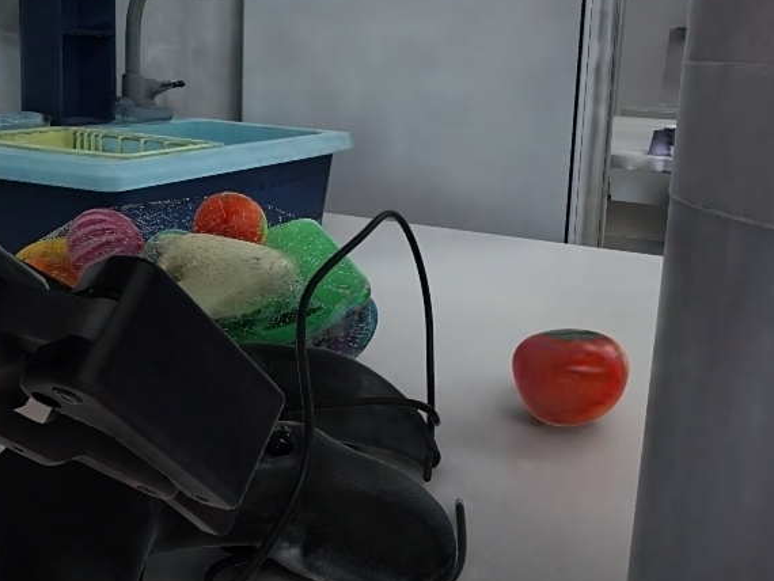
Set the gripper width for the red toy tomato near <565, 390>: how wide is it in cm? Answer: 5.9
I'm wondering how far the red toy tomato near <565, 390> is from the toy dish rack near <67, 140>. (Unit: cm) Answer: 55.4
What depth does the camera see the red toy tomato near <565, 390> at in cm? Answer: 45.0
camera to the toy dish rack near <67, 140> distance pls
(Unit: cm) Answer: 82.1
